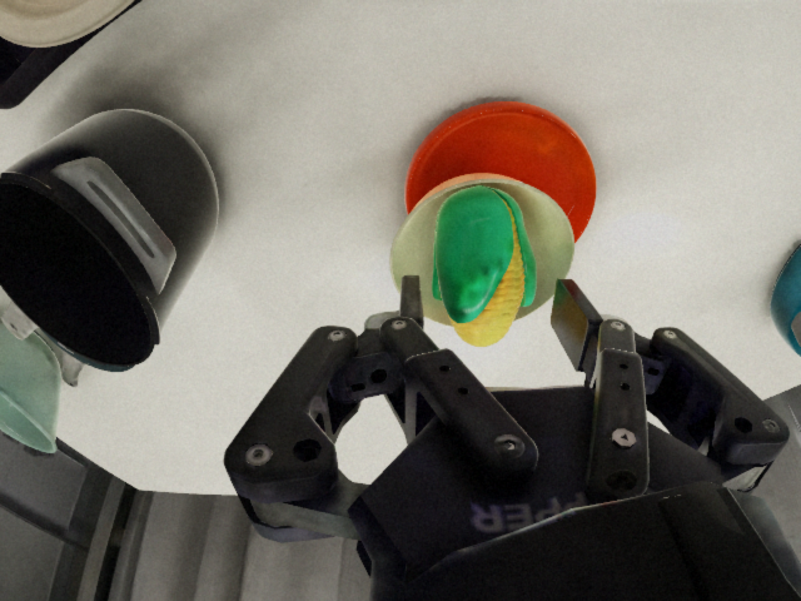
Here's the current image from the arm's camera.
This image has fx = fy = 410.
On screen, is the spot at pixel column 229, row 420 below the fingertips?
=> Yes.
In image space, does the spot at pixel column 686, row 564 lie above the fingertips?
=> No.
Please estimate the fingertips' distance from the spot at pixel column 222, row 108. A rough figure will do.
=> 15 centimetres.
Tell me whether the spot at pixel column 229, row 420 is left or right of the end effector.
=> Left.
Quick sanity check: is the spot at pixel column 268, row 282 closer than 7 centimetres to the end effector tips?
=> No.
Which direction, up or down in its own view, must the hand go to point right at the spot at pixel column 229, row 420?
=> Down.
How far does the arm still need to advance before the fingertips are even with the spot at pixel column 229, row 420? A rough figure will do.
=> 12 centimetres.
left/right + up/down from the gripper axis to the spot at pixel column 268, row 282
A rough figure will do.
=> 12 centimetres to the left / 3 centimetres down.
